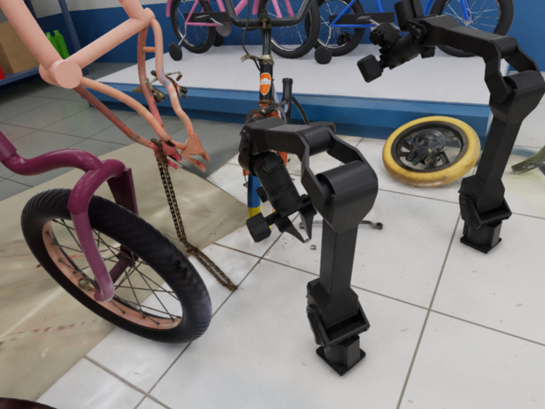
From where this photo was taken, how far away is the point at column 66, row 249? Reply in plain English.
The camera depth at the point at column 66, row 249 is 44.3 inches.

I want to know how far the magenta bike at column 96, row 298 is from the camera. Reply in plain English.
From the lens, the magenta bike at column 96, row 298 is about 26.9 inches away.

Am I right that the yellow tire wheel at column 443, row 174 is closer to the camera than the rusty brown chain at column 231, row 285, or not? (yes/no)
no

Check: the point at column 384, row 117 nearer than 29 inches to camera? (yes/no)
no

